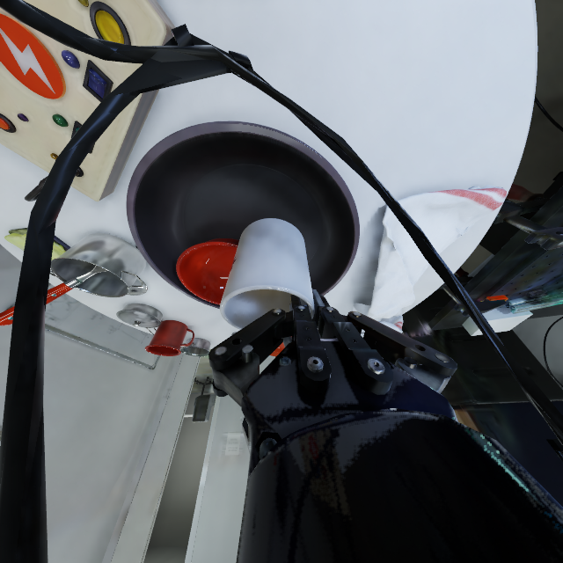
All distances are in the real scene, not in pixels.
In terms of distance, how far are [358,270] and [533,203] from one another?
30.0cm

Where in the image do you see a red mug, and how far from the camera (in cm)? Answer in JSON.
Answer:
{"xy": [174, 338], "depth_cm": 47.4}

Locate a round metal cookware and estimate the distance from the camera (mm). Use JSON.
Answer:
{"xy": [135, 320], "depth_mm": 429}

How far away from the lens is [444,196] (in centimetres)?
22.1

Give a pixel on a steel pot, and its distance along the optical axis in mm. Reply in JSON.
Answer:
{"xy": [72, 266], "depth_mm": 272}

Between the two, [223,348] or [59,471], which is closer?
[223,348]

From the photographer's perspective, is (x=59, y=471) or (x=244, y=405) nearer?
(x=244, y=405)

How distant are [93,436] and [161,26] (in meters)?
1.663

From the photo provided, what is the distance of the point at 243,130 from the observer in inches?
5.46

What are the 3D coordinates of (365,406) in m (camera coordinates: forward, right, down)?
(0.062, 0.032, 0.047)

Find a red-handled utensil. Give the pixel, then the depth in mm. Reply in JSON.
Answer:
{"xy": [69, 285], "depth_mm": 261}

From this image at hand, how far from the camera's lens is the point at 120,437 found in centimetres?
107.4

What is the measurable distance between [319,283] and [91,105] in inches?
13.63

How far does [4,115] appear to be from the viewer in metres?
0.150

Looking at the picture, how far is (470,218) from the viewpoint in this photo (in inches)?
9.27

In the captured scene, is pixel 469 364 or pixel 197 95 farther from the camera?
pixel 469 364

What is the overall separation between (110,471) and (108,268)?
5.247 ft

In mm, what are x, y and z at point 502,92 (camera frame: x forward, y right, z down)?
(167, 225, -192)

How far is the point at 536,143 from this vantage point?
789 mm

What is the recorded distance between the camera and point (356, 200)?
0.245 m

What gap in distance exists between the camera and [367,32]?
140 mm
